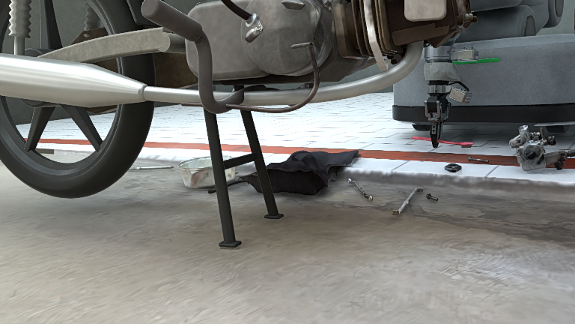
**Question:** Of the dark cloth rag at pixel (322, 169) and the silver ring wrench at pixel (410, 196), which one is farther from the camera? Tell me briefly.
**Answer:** Looks like the dark cloth rag.

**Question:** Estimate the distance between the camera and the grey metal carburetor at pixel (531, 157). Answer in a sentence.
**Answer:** That's 1002mm.

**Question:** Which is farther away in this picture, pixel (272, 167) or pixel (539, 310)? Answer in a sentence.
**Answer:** The farther one is pixel (272, 167).

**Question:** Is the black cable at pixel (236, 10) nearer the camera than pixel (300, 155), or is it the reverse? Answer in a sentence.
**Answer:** The nearer one is the black cable at pixel (236, 10).

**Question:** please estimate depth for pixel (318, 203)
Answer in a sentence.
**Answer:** I'd estimate 1076mm.

